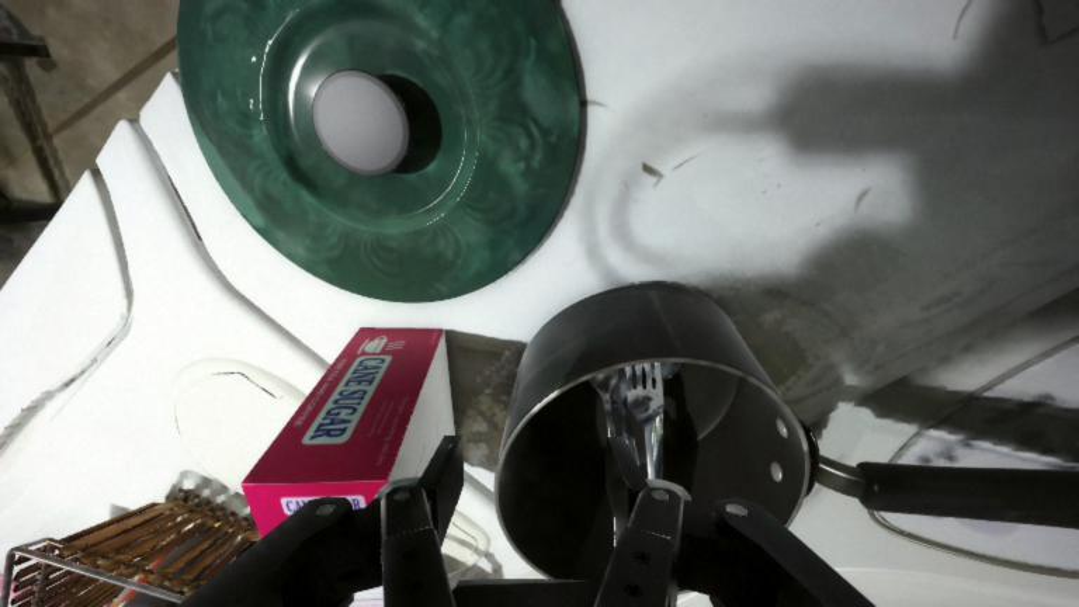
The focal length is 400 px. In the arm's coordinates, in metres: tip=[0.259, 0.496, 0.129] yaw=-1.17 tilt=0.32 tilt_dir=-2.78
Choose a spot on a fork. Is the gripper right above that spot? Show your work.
Fork: at (639, 406)
Where the gripper would land: (539, 291)
Error right in the image ≈ 0.075 m
Error up in the image ≈ -0.074 m
Image right, in the arm's axes = (cos(yaw), sin(yaw)) = (cos(-1.17), sin(-1.17)) = (0.390, -0.921)
Image up, in the arm's axes = (-sin(yaw), cos(yaw)) = (0.921, 0.390)
Move = error right × image right + error up × image up = 0.075 × (0.390, -0.921) + (-0.074) × (0.921, 0.390) = (-0.039, -0.098) m
Target = tip + move = (0.259, 0.496) + (-0.039, -0.098) = (0.220, 0.398) m
Distance to move = √((-0.039)² + (-0.098)²) = 0.105 m
Lined up (within 0.02 m)? 0.105 ≥ 0.02, so no
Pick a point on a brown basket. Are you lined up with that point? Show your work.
Brown basket: at (120, 543)
Where the gripper would land: (539, 291)
Error right in the image ≈ -0.333 m
Error up in the image ≈ -0.191 m
Image right, in the arm's axes = (cos(yaw), sin(yaw)) = (cos(-1.17), sin(-1.17)) = (0.390, -0.921)
Image up, in the arm's axes = (-sin(yaw), cos(yaw)) = (0.921, 0.390)
Move = error right × image right + error up × image up = -0.333 × (0.390, -0.921) + (-0.191) × (0.921, 0.390) = (-0.306, 0.232) m
Target = tip + move = (0.259, 0.496) + (-0.306, 0.232) = (-0.047, 0.728) m
Distance to move = √((-0.306)² + 0.232²) = 0.384 m
Lined up (within 0.02 m)? 0.384 ≥ 0.02, so no
